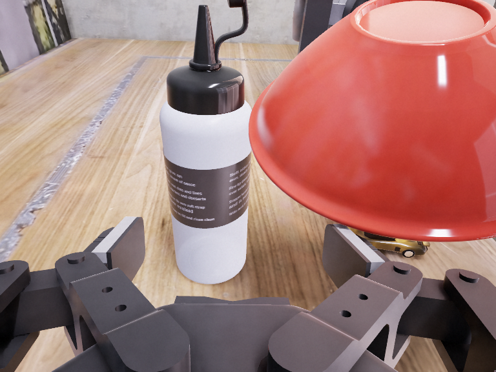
- What's the offset between my fingertips and the white bottle at (203, 242), per axis of my own frame? Reply in plain English.
- My fingers reach the white bottle at (203, 242) once I move 25 millimeters left, 40 millimeters down and 73 millimeters forward.
- Tell me whether the hand should shift up or down, as the wrist camera sees it, to point at pixel (305, 20). Reply in plain English.
- In the wrist camera frame, the gripper points at pixel (305, 20) by going up.
- does the gripper need to shift left to line up with pixel (106, 175)
Write 1 for yes and 0 for no.
- 1
- Is 500 millimeters more than the distance from the fingertips to pixel (166, 196)? Write 1 for yes and 0 for no.
- 1
- Horizontally speaking, is pixel (305, 20) right of the tool tip? Write 1 for yes and 0 for no.
- 1
- What distance along the pointing axis separates the jaws from pixel (106, 175)? Reply in plain English.
- The gripper's remaining advance to be level with pixel (106, 175) is 241 millimeters.
